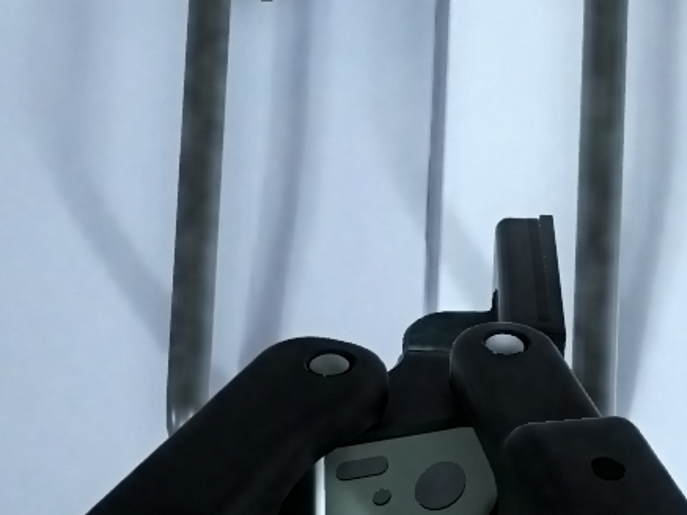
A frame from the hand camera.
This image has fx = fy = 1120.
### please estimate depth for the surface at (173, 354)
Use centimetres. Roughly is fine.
21 cm

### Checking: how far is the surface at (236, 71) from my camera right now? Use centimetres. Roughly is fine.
25 cm

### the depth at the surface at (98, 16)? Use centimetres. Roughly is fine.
26 cm

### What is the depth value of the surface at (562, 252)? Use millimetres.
226 mm

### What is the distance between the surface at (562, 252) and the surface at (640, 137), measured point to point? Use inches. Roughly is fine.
1 in

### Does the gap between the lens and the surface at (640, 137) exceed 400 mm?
nope

